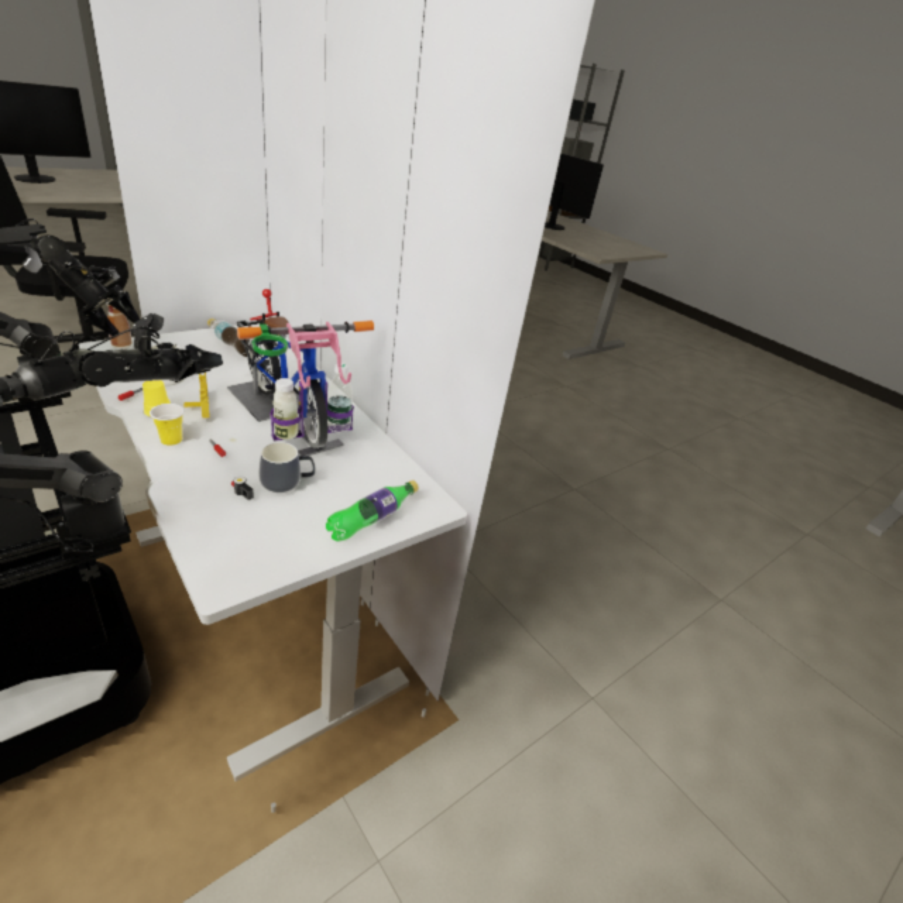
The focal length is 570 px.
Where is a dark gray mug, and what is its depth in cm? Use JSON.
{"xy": [280, 470], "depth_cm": 125.5}
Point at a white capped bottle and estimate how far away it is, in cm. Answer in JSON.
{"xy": [287, 392], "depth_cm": 133.7}
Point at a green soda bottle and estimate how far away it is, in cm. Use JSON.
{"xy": [383, 508], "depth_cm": 123.6}
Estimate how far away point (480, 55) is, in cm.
97.2
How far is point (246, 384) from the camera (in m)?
1.662
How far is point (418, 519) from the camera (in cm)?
129.1
